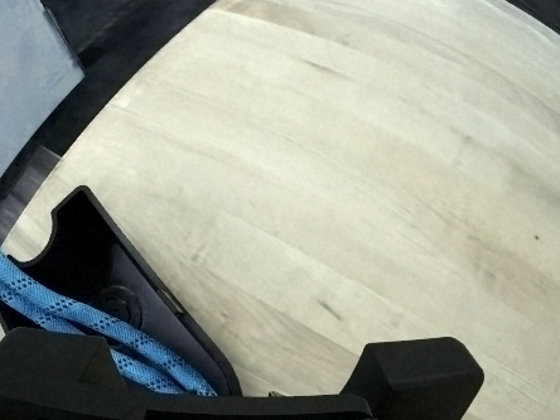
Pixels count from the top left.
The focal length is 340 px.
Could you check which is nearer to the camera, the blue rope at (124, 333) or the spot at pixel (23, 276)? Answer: The spot at pixel (23, 276).
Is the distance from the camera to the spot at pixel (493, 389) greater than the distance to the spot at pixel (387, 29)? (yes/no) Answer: No.
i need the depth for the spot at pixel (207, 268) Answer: 218 millimeters.
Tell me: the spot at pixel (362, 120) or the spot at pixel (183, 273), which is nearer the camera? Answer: The spot at pixel (183, 273).
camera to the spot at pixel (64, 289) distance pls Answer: 184 millimeters.
